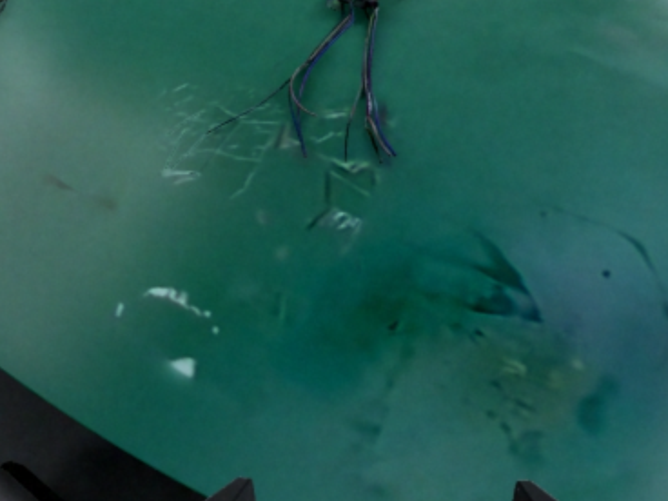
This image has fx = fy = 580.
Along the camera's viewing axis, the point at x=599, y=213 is 0.305 m out.
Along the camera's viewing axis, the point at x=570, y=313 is 0.279 m out.
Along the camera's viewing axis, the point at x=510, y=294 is 0.287 m out.
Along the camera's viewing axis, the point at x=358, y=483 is 0.250 m out.
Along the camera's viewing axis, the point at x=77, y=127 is 0.364 m out.
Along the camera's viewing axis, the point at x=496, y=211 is 0.310 m out.
